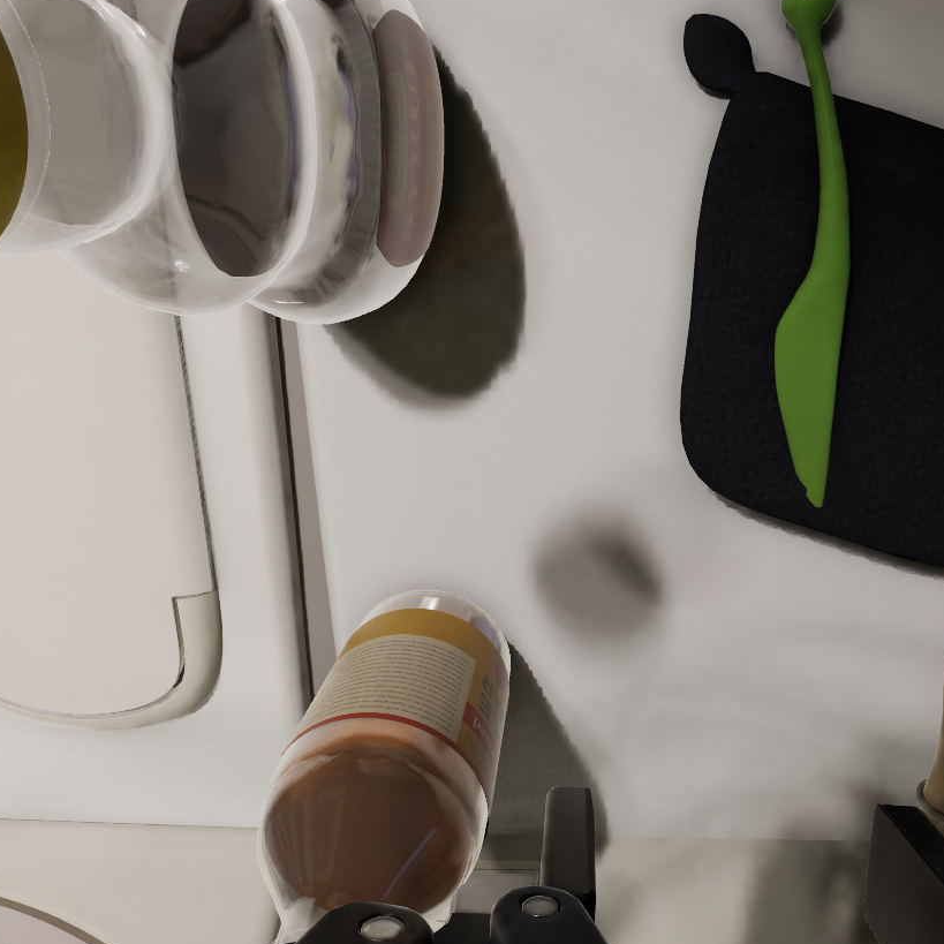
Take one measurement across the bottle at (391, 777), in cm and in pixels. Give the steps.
True size ~ 6.3 cm
Endpoints: (281, 760), (493, 794)
Size in pixels = sqrt((493 - 281)**2 + (794 - 760)**2) = 215 px
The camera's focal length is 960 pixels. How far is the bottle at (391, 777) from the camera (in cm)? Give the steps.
Depth = focal length * true size / size in pixels = 960 * 6.3 / 215 = 28.1 cm
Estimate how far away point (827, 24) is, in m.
0.30
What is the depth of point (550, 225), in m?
0.33
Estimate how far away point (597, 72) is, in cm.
30.6
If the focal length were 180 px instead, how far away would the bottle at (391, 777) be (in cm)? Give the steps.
Depth = focal length * true size / size in pixels = 180 * 6.3 / 215 = 5.3 cm
